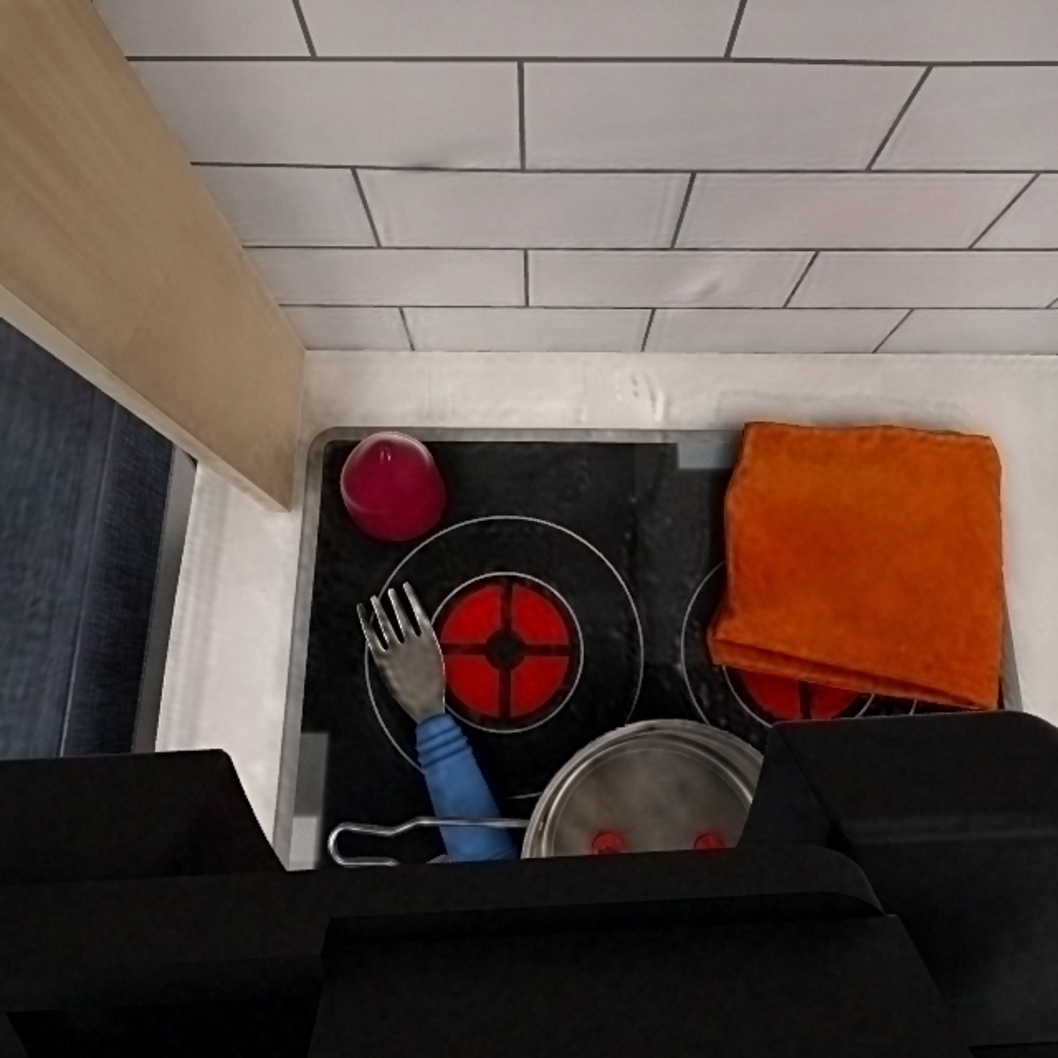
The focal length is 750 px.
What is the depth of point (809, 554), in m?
0.288
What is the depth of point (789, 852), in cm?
4.0
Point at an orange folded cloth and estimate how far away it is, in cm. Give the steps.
Position in the image: (857, 546)
Endpoints: (725, 544), (1003, 574)
Apparent size = √((1003 - 725)² + (574 - 544)²) = 280 px
Physical size ≈ 10.6 cm
Distance = focal length · physical size / apparent size = 750 · 10.6 / 280 = 28.4 cm
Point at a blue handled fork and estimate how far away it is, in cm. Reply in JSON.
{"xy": [410, 673], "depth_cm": 28.4}
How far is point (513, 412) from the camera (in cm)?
31.6
